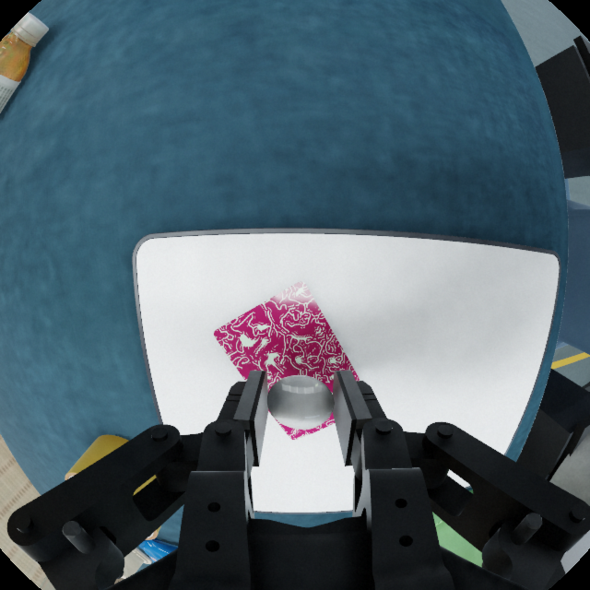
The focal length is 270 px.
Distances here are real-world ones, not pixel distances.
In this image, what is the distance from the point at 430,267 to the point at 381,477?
0.381ft

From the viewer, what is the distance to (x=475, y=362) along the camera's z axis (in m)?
0.145

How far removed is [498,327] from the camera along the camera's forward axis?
0.460 feet

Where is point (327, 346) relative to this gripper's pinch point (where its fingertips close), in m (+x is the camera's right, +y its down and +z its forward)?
(0.015, -0.016, 0.032)

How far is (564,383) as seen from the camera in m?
0.284

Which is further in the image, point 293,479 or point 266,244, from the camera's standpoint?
point 293,479

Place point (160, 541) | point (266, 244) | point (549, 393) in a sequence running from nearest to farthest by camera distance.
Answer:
point (266, 244) → point (160, 541) → point (549, 393)

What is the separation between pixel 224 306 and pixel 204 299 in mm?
12

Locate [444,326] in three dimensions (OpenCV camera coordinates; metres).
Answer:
(0.088, 0.019, 0.140)

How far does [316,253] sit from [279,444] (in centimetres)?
12.2

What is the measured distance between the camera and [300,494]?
16.7 cm

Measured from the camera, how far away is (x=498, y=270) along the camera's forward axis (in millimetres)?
133

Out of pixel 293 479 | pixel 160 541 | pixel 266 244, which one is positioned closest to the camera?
pixel 266 244

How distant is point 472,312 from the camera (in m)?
0.138

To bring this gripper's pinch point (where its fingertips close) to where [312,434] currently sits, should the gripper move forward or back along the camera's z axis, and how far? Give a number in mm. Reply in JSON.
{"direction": "forward", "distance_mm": 47}

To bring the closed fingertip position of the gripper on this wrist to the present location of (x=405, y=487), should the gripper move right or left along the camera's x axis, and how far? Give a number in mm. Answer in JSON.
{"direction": "right", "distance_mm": 20}

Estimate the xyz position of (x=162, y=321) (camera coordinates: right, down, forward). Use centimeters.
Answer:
(-7.5, 1.5, 13.8)

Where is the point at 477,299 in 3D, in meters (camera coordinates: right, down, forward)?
(0.110, 0.003, 0.136)

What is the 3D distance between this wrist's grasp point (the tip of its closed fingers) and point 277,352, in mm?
37

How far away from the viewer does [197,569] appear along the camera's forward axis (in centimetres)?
2.4

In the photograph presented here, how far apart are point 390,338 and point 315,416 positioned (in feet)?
0.205

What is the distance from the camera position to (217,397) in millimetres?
148

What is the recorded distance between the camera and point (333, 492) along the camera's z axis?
6.59 inches

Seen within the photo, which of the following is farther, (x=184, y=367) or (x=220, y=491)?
(x=184, y=367)

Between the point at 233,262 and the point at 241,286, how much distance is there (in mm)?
13

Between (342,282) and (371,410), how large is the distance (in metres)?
0.068

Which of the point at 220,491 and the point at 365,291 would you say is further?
the point at 365,291
